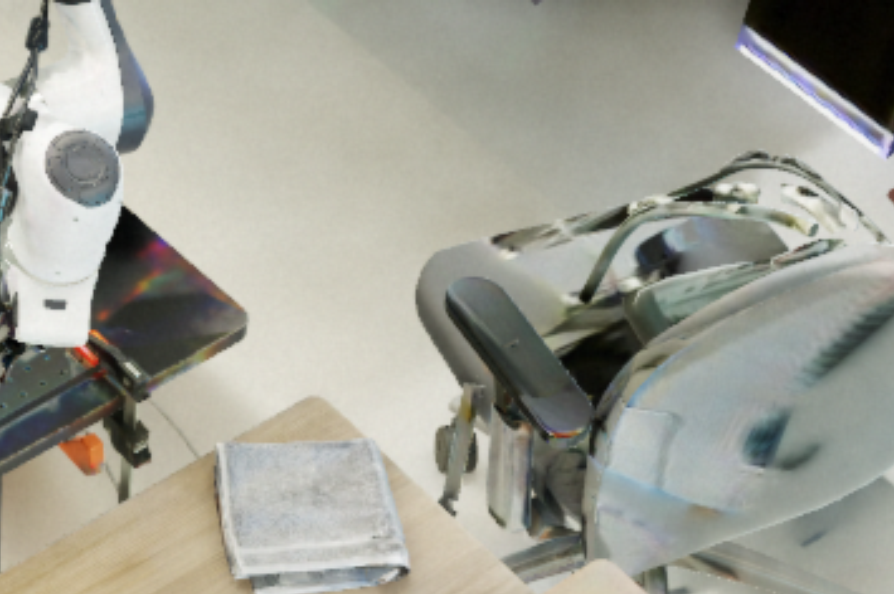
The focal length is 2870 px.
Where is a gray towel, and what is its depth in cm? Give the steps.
Position in the image: (316, 537)
Endpoints: (219, 523), (395, 501)
Size in the image = sqrt((395 - 219)**2 + (523 - 501)**2) = 177 px
True size ~ 17.8 cm
Depth = focal length * true size / size in the image = 2870 * 17.8 / 177 = 288.6 cm
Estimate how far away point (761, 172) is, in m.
4.382
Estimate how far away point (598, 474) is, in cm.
317.4
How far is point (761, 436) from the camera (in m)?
3.132
